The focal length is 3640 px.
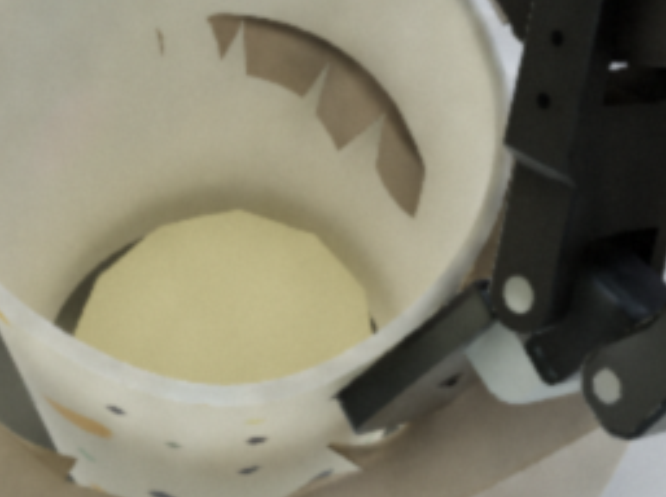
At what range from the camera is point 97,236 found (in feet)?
2.086

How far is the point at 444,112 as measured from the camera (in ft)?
1.876

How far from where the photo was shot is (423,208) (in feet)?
1.952

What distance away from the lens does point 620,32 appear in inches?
19.56

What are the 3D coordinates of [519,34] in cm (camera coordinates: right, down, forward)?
(2.6, -3.0, 50.9)

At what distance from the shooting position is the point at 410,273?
0.611m

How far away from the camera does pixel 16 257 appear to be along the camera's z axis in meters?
0.608

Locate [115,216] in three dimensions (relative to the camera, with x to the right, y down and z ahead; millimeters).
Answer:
(-38, -6, 635)

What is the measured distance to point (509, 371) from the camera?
522 mm

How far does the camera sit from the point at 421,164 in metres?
0.589

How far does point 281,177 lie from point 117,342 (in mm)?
40

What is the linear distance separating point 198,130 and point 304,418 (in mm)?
85

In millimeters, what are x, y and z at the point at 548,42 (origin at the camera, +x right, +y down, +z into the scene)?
(29, -28, 499)

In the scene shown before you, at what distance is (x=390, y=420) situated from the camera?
548mm
